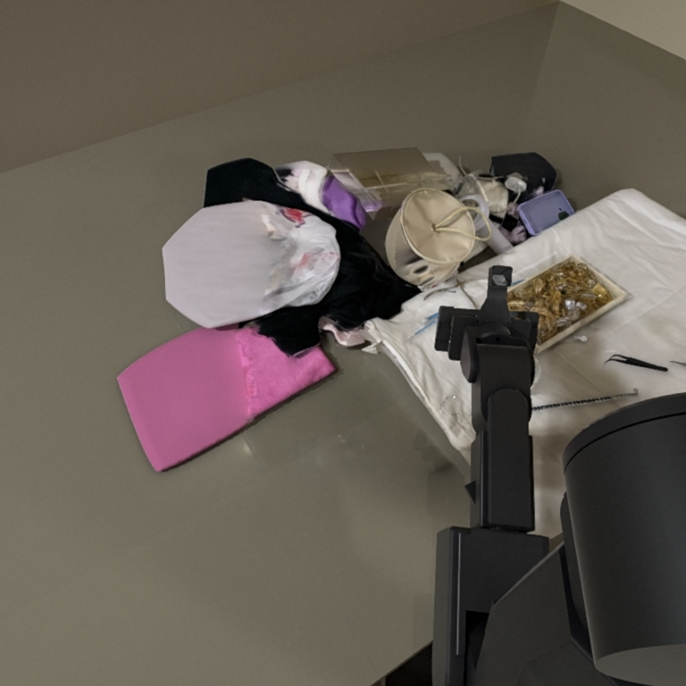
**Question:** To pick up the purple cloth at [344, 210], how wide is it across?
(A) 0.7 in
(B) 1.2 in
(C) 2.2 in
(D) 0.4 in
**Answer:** (C)

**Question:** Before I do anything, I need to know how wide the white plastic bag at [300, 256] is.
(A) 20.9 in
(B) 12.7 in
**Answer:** (B)

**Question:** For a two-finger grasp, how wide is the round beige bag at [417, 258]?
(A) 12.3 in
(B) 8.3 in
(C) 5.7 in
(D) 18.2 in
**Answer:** (C)

